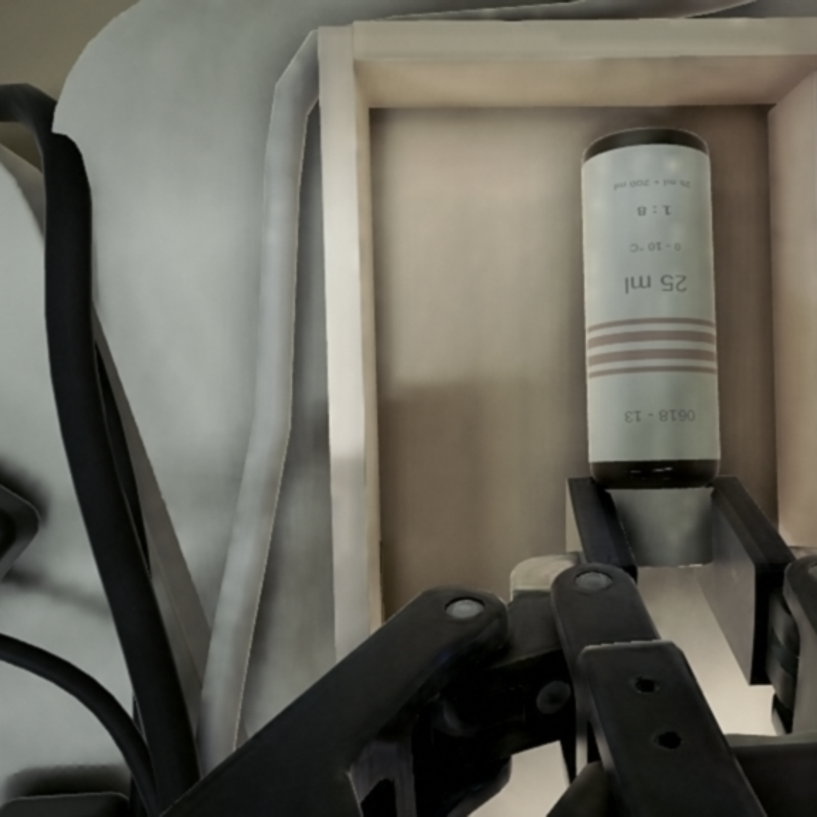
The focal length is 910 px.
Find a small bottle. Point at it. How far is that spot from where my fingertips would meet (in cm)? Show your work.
Where the fingertips would meet: pixel (649, 522), depth ≈ 17.4 cm
Small bottle: pixel (657, 424), depth ≈ 15.6 cm
Ahead = object depth − fingertip depth = 15.6 − 17.4 = -1.8 cm
Right of the fingertips ≈ -0.1 cm
Down from the fingertips ≈ -1.9 cm
Total distance = √(ahead² + right² + down²) = √((-1.8)² + (-0.1)² + (-1.9)²) = 2.6 cm
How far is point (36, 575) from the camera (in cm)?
18.1
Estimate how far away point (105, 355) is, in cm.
19.2
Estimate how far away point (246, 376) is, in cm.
18.3
